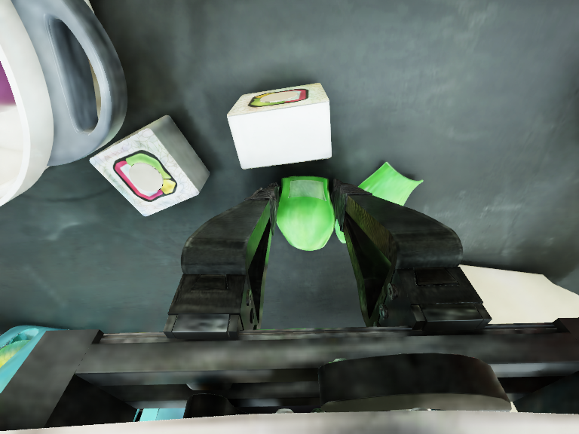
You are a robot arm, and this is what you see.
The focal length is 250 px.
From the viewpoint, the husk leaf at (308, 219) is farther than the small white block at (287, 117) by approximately 71 mm.
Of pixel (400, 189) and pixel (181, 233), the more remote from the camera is pixel (181, 233).
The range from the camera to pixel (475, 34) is 104 mm.
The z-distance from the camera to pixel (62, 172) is 144 mm.
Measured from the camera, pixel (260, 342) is 62 mm away.
